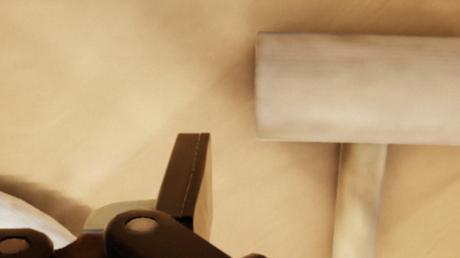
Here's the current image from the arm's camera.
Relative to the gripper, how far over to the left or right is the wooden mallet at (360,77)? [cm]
Left 0.5 centimetres.
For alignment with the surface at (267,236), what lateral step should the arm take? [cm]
Left 2.9 centimetres.
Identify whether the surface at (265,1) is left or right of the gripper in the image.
Left.
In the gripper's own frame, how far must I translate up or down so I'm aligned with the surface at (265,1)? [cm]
Up 2.3 centimetres.
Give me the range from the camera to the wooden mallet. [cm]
About 19.0 centimetres.
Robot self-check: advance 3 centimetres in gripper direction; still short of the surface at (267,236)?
Yes.
